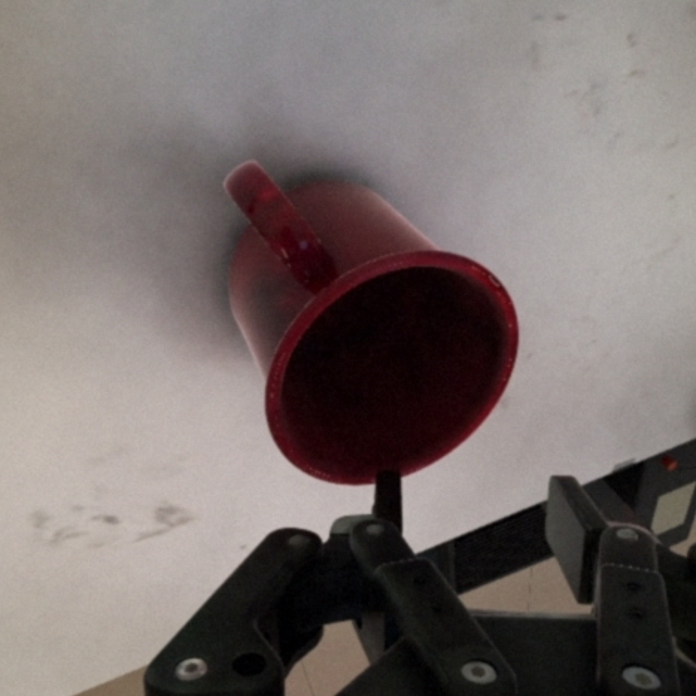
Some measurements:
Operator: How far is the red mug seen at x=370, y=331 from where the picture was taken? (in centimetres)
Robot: 32.8 centimetres
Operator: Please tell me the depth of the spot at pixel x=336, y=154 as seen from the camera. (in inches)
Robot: 10.9 inches
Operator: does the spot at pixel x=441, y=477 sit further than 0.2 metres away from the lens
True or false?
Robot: True
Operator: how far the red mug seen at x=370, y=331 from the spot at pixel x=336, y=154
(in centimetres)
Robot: 9.0 centimetres
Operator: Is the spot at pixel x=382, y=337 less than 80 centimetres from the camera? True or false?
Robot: True
